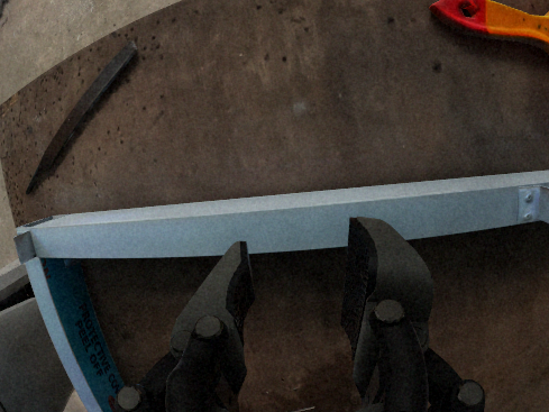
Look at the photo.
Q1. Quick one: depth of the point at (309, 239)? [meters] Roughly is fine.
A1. 0.17 metres.

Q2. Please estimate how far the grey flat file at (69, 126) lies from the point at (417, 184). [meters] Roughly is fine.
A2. 0.29 metres.

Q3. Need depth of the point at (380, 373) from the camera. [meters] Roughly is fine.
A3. 0.07 metres.

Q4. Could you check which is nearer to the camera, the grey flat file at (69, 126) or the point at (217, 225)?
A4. The point at (217, 225).

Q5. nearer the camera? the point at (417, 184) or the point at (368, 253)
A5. The point at (368, 253).

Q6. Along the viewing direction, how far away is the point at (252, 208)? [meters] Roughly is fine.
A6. 0.18 metres.

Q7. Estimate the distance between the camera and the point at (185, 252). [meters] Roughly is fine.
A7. 0.19 metres.

